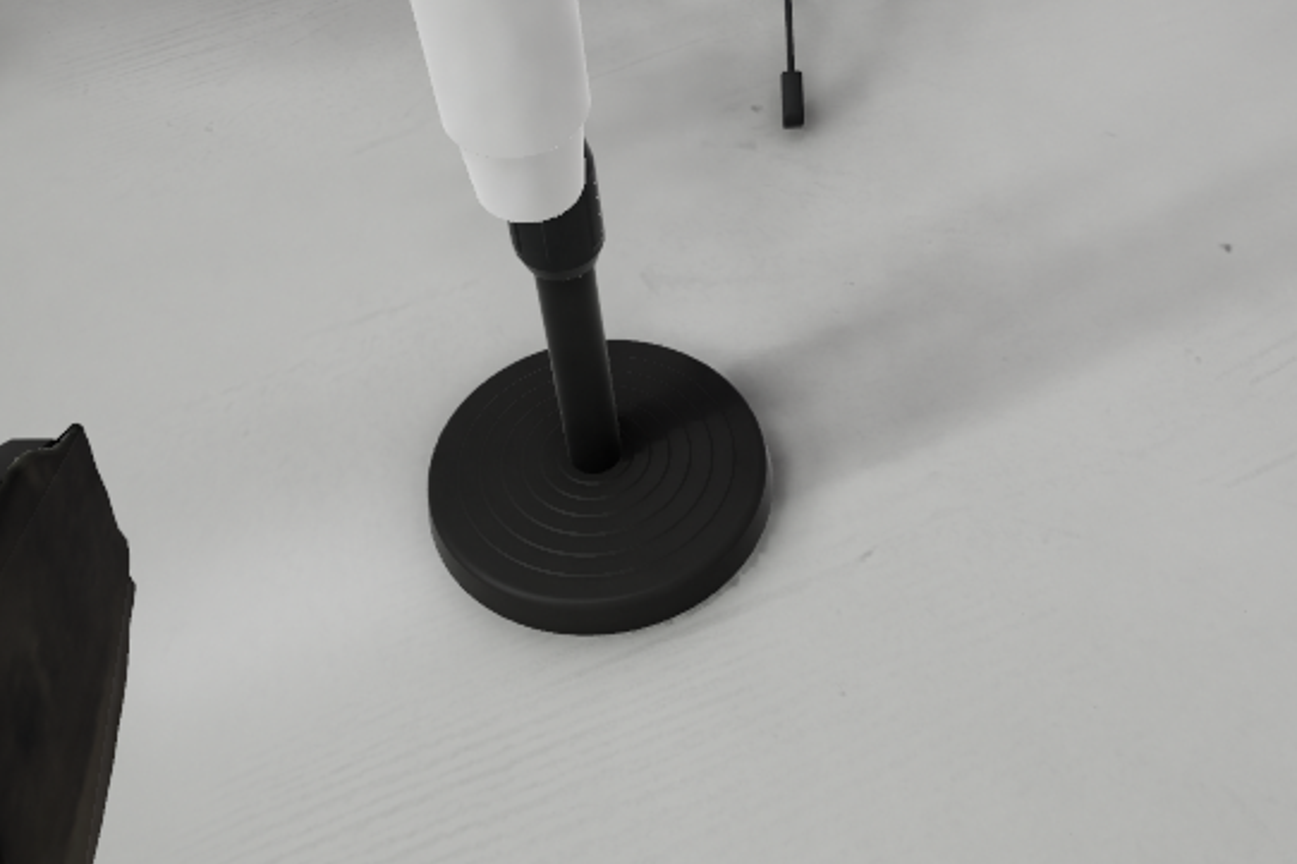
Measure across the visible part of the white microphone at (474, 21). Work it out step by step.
Actual size ≈ 3.1 cm
Endpoints: (418, 29), (578, 9)
Size in the image = √((578 - 418)² + (29 - 9)²) = 161 px
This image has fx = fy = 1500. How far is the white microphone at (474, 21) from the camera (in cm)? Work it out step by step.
Depth = focal length × actual size / size in the image = 1500 × 3.1 / 161 = 28.9 cm
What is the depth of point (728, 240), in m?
0.564
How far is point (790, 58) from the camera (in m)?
0.594
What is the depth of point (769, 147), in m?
0.597
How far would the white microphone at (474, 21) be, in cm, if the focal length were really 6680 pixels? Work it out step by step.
Depth = focal length × actual size / size in the image = 6680 × 3.1 / 161 = 128.6 cm
